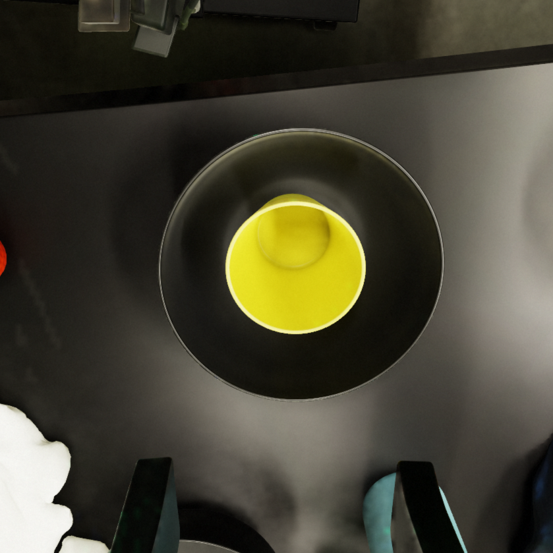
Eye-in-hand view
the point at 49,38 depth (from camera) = 41 inches
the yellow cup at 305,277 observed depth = 16 inches
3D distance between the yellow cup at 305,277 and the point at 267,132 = 4 inches
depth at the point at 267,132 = 13 inches
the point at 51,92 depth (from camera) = 43 inches
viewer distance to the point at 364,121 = 15 inches
